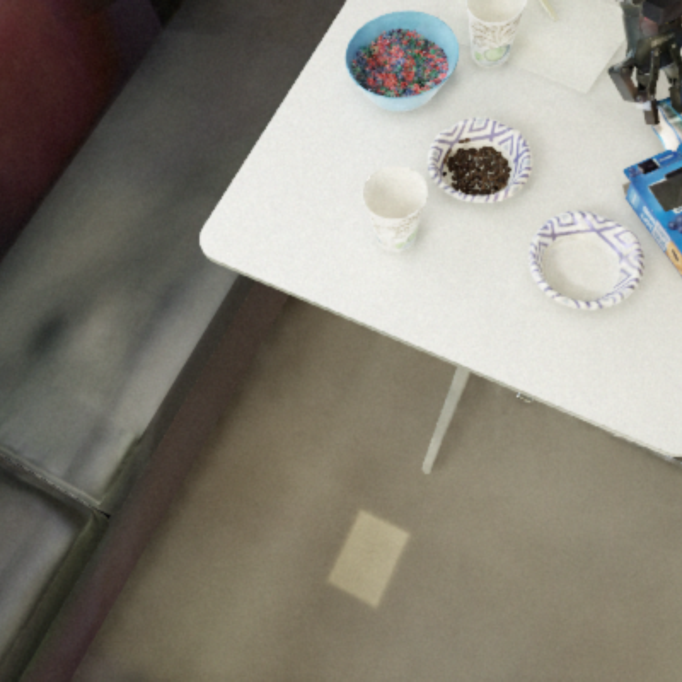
<question>I want to know how far the wrapped bar at (676, 130) is from the camera. Use inches.</question>
<answer>42.5 in</answer>
<question>Now find how far the wrapped bar at (676, 130) is from the paper cup at (393, 200). Use inches.</question>
<answer>16.3 in</answer>
<question>What does the empty patterned paper bowl at (573, 270) measure across? Use inches.</question>
<answer>5.9 in</answer>
<question>Actual length of the paper cup at (393, 200), please. Use inches.</question>
<answer>4.9 in</answer>
<question>What is the width of the patterned bowl at (497, 135)? Use inches.</question>
<answer>5.9 in</answer>
<question>How much jaw opening does the paper cup at (393, 200) require? Use inches.</question>
<answer>3.4 in</answer>
<question>Let me check the distance from the patterned bowl at (497, 135) to the empty patterned paper bowl at (573, 270). Use inches.</question>
<answer>9.5 in</answer>
